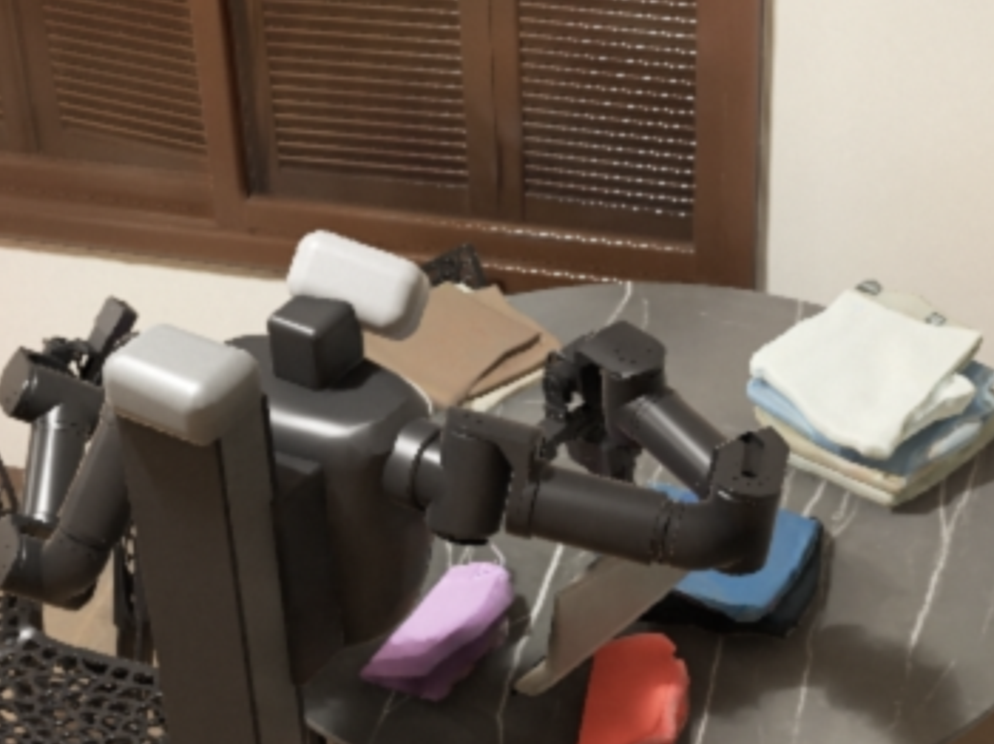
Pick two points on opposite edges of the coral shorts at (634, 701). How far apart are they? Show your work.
Real size ≈ 13.8 cm
Endpoints: (585, 701), (690, 701)
Size in the image = 690 - 585 = 105 px
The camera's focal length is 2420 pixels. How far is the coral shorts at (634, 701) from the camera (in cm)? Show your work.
Distance from the camera = focal length × real size / size in the image = 2420 × 13.8 / 105 = 318.1 cm
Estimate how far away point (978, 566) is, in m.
3.384
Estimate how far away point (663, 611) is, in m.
3.306
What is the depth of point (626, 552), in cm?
265.1
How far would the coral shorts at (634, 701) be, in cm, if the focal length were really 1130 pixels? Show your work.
Distance from the camera = focal length × real size / size in the image = 1130 × 13.8 / 105 = 148.5 cm
